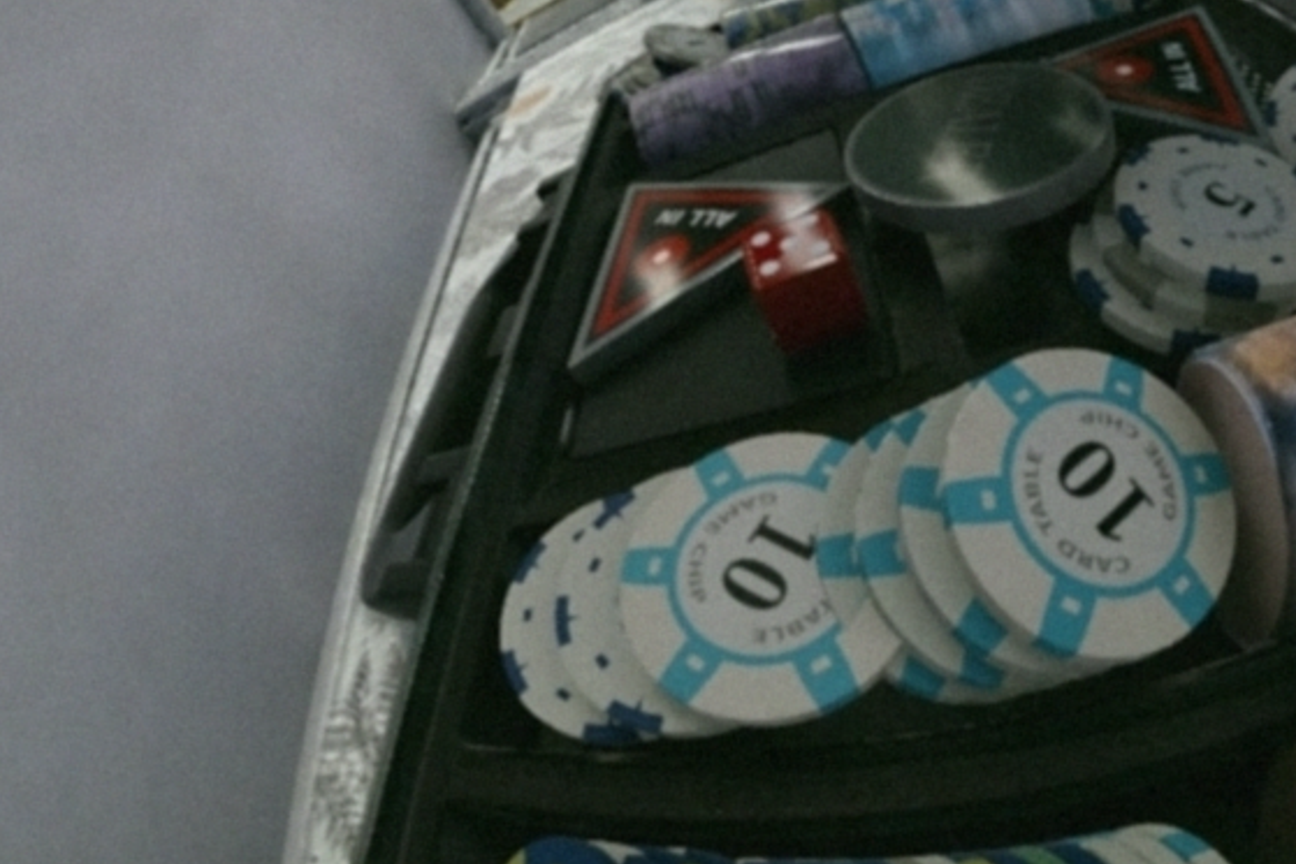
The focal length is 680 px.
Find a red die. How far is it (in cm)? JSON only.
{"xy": [828, 299], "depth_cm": 10.6}
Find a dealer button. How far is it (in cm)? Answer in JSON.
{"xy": [1009, 154], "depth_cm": 9.7}
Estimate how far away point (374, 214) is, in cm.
43.6
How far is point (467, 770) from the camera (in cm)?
9.0
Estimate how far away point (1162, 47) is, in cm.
10.7
